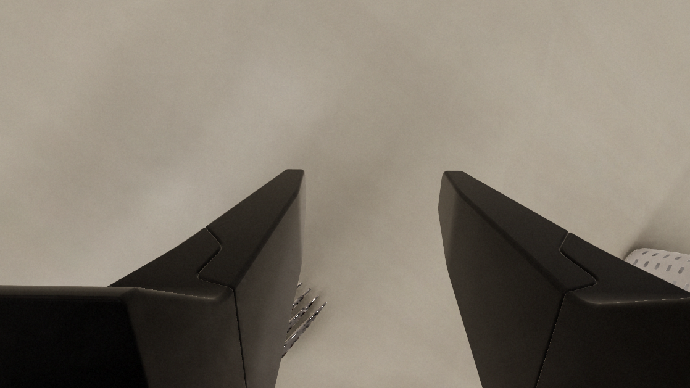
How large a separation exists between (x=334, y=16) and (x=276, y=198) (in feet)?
0.631

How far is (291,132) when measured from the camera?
0.835 ft

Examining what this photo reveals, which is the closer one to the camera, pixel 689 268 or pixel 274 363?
pixel 274 363

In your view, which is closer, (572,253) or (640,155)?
(572,253)

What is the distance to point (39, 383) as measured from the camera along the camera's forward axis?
0.128 feet

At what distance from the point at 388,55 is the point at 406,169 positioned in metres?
0.063

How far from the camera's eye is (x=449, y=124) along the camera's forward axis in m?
0.280

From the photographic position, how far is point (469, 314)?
0.298ft

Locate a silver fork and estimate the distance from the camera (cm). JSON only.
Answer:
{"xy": [311, 318], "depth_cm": 25.4}

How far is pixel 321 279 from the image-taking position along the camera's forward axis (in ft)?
0.871

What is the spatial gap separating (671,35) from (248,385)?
36.1cm

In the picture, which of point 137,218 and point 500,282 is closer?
point 500,282

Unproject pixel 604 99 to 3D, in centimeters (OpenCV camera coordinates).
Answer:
(16.1, -5.9, 31.0)

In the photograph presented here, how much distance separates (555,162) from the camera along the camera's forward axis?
0.303 metres

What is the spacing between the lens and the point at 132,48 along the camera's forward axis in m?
0.229

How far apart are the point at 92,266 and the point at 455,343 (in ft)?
0.663

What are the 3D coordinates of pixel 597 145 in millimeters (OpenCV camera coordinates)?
(157, -30, 311)

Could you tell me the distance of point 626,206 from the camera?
321mm
